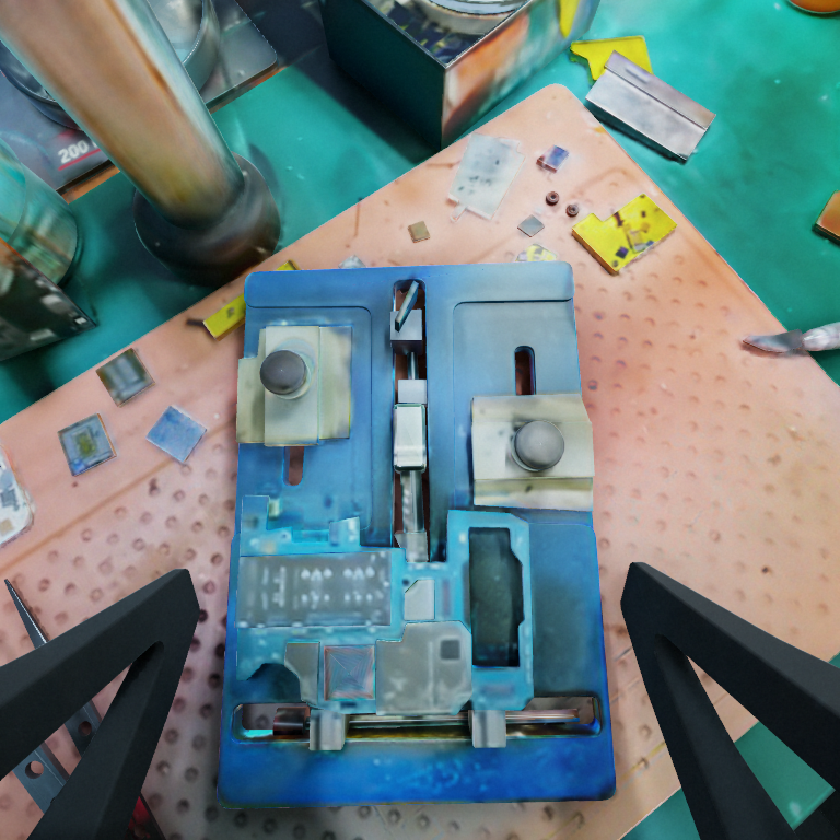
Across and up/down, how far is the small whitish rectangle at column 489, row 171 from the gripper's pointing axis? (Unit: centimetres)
Shift 2.4 cm to the right and 8.9 cm up.
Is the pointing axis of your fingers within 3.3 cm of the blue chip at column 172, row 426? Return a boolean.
false
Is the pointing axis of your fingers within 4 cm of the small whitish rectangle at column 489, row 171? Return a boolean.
false
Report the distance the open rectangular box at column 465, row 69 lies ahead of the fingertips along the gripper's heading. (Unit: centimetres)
7.4 cm in the pointing direction.
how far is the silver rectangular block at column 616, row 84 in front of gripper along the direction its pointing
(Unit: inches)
3.9 in from the fingertips.
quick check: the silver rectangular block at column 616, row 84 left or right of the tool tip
Right, as far as I can tell.
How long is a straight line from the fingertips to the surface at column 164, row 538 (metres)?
About 0.068 m from the surface at column 164, row 538.
